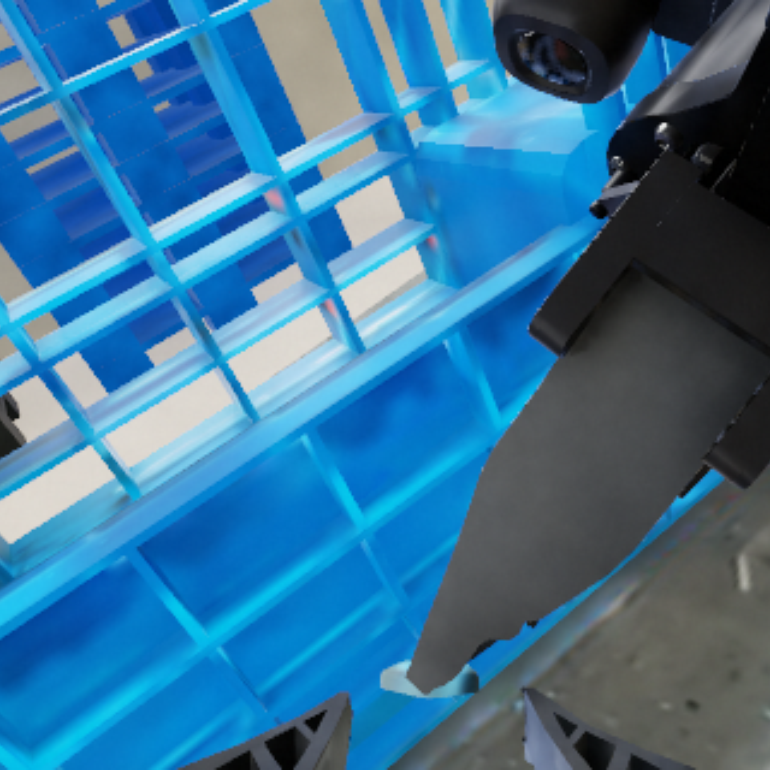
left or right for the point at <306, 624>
left
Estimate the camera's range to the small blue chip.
12.7 centimeters
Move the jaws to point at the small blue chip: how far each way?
0.5 centimeters right, 0.4 centimeters up
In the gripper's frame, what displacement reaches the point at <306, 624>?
4.8 centimeters left, 5.1 centimeters down, 17.4 centimeters forward
